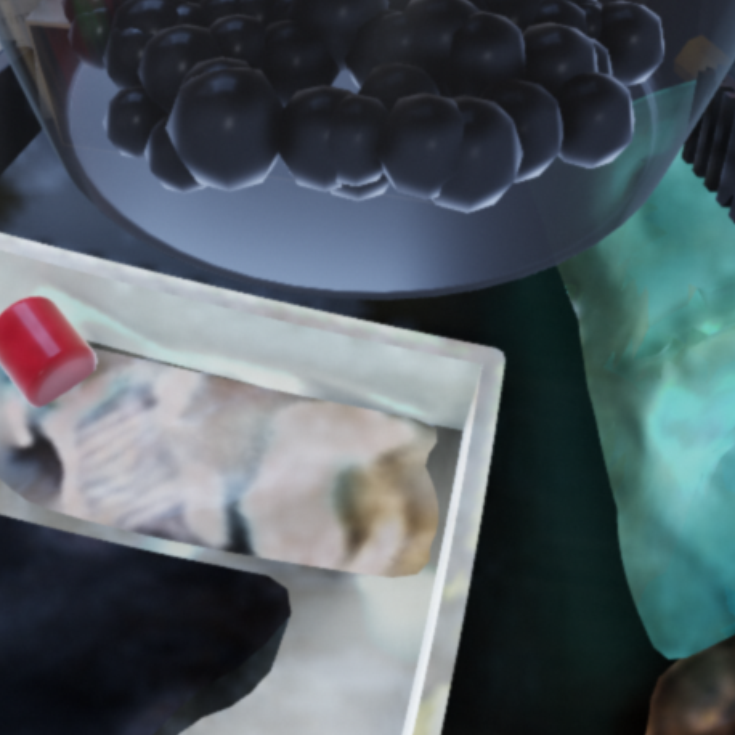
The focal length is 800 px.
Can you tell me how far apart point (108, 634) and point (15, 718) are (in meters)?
0.02

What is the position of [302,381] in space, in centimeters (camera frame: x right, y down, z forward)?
(-1.3, 0.3, 16.3)

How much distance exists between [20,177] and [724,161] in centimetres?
18.5

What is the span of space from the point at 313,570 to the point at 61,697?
0.208 feet

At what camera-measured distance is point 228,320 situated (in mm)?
150

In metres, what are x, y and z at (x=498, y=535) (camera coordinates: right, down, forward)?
(0.026, 0.034, 0.158)

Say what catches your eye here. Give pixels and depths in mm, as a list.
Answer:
- clear round plastic tub (182, 5): 48 mm
- crumpled packet (313, 487): 140 mm
- red cap (34, 336): 144 mm

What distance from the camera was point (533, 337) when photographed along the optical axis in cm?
18.2

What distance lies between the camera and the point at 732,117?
8.1cm

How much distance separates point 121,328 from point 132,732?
0.09 metres

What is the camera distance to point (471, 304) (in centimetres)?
18.7

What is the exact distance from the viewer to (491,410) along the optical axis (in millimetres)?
138

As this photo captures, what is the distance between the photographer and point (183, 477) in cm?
13.8

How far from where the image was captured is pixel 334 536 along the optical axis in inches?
5.45

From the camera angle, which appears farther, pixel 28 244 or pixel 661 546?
pixel 28 244

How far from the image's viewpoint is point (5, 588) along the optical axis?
0.10 meters
